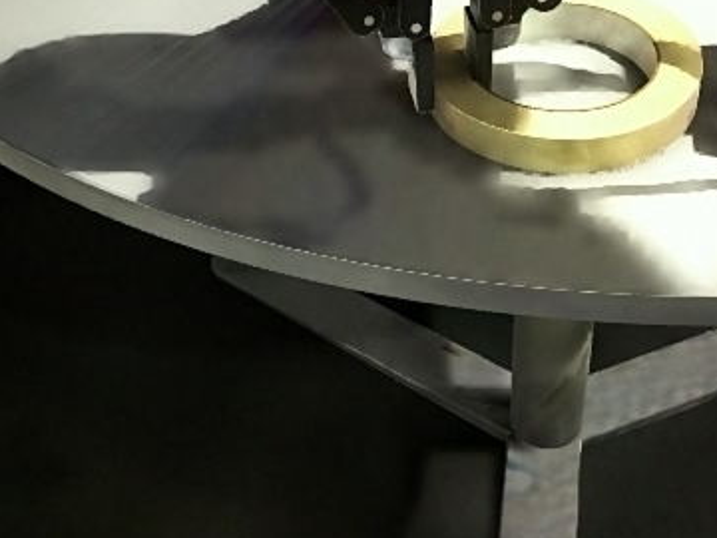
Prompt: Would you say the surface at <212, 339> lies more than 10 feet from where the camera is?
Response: No

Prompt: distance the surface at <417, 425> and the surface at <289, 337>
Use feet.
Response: Approximately 0.7 feet

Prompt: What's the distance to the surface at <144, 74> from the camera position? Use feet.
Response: Approximately 1.7 feet

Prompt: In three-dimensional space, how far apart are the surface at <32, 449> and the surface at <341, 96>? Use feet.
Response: Approximately 3.0 feet

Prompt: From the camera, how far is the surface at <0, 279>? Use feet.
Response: Approximately 4.8 feet

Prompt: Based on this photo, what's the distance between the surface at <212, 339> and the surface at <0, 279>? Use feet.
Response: Approximately 1.0 feet

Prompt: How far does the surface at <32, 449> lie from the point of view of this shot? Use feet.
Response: Approximately 4.2 feet

